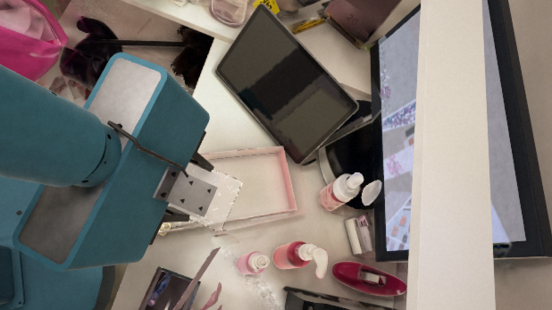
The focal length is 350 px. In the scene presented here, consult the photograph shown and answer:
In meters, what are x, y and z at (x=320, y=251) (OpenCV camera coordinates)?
(0.060, 0.132, 0.472)

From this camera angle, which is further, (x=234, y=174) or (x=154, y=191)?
(x=234, y=174)

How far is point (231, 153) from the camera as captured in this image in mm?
636

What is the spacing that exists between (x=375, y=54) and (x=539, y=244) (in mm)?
473

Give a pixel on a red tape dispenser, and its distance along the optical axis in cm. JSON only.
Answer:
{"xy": [355, 279], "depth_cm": 60.5}

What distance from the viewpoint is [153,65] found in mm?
232

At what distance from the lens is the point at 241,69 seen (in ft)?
2.207

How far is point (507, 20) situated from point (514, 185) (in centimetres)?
22.8

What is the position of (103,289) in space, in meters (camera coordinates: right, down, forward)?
(-0.498, 0.389, 1.001)

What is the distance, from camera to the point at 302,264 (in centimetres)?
51.5

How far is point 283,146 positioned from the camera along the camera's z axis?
681 millimetres

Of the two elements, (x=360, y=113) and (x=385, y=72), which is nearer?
(x=385, y=72)

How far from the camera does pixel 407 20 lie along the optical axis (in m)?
0.641

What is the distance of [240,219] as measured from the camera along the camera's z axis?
0.607 metres

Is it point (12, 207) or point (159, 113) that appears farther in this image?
point (12, 207)

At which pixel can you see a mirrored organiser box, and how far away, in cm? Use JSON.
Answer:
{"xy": [176, 295], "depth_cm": 51.7}

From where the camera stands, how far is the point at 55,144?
16.6cm

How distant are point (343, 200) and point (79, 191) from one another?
0.441m

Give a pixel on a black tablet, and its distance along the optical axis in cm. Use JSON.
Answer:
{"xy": [278, 54], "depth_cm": 62.8}

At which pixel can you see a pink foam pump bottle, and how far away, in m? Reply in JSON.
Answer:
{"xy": [331, 204], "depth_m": 0.623}

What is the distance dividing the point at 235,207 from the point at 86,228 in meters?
0.418
